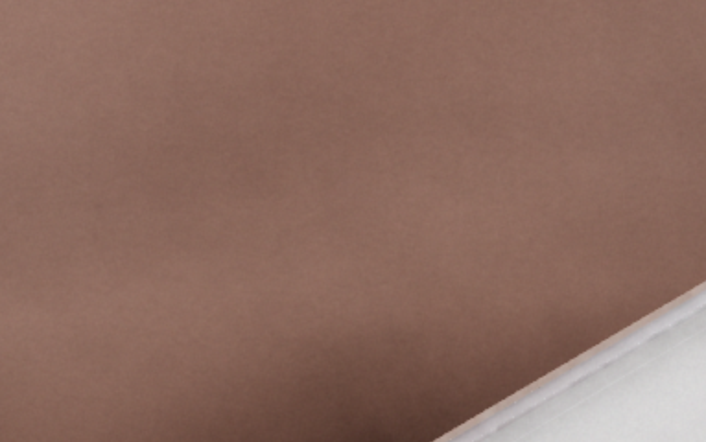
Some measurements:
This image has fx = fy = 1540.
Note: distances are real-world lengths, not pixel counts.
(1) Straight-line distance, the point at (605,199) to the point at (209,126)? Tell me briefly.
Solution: It's about 9.3 centimeters.
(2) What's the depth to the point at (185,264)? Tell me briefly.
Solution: Close to 36.0 centimeters.
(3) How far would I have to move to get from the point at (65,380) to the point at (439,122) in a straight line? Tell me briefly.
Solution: I get 10.5 centimeters.
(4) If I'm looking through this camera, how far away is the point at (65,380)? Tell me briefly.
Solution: 36.2 centimeters.
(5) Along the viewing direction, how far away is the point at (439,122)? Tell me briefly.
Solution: It's 35.4 centimeters away.
